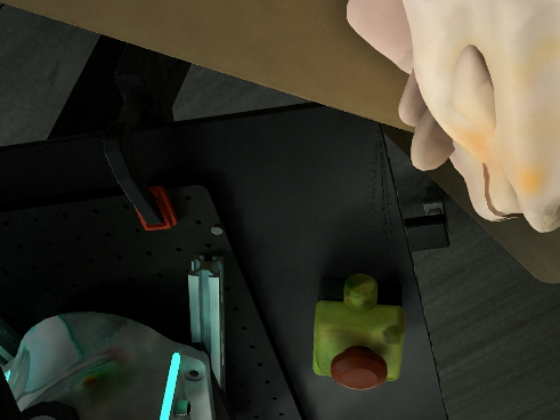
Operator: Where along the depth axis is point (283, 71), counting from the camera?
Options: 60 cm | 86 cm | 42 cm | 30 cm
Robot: 42 cm
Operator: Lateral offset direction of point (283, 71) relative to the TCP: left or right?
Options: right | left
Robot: left
